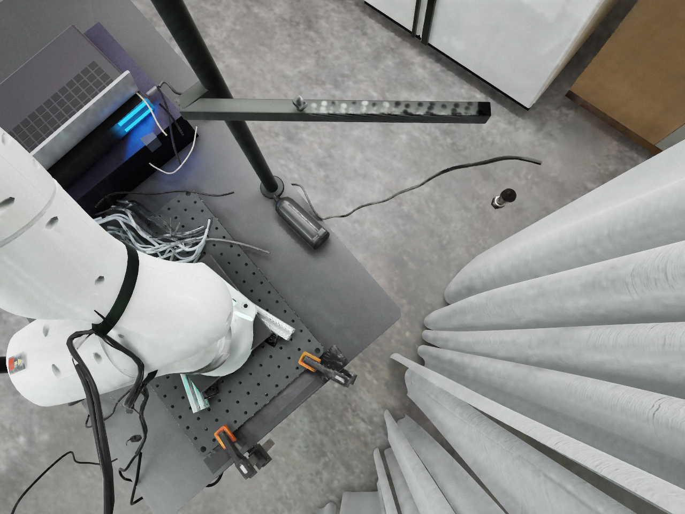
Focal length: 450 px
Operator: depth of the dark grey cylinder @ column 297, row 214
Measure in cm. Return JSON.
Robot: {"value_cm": 89.8}
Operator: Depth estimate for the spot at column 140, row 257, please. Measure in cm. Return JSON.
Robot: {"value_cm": 47.4}
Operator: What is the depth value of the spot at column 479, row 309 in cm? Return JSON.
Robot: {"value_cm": 96.1}
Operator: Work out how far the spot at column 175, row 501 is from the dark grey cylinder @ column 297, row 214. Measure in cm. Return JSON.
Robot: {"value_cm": 59.6}
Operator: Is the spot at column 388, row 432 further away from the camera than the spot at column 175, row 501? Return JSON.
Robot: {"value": true}
